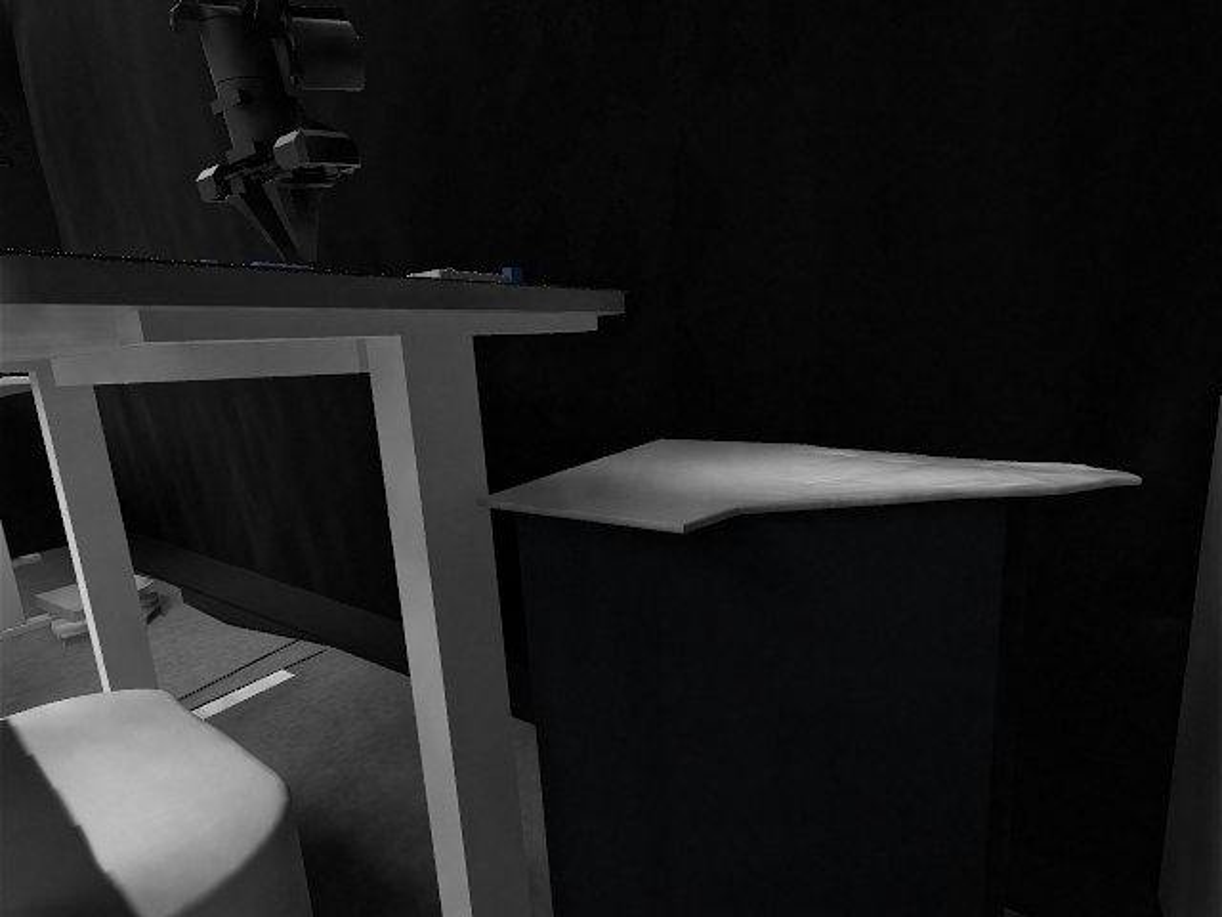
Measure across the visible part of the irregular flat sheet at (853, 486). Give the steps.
Actual size ≈ 52.5 cm
Opposite edges: (517, 486), (1113, 486)
Apparent size = 1113 - 517 = 596 px
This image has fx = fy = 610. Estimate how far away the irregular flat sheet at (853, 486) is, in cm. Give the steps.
Depth = focal length × actual size / apparent size = 610 × 52.5 / 596 = 53.7 cm
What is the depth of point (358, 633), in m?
1.807
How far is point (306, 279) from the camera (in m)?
0.420
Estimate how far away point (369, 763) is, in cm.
125.2
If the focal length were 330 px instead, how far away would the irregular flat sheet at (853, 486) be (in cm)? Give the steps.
Depth = focal length × actual size / apparent size = 330 × 52.5 / 596 = 29.1 cm
